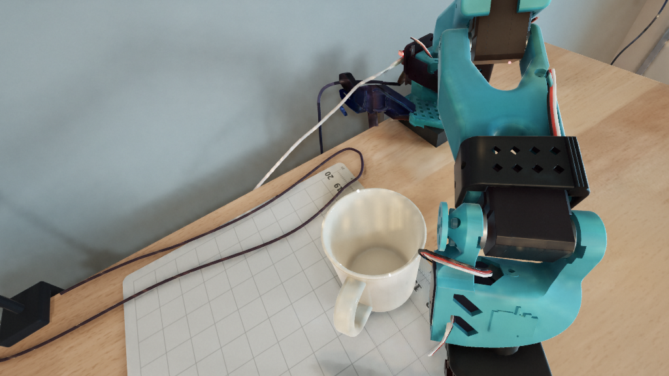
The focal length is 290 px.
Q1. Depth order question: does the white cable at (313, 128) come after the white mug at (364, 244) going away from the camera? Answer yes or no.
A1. Yes

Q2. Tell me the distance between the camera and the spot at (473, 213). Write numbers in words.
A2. Thirteen centimetres

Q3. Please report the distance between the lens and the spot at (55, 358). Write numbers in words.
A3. Thirty centimetres

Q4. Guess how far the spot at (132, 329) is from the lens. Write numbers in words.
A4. Thirty-one centimetres

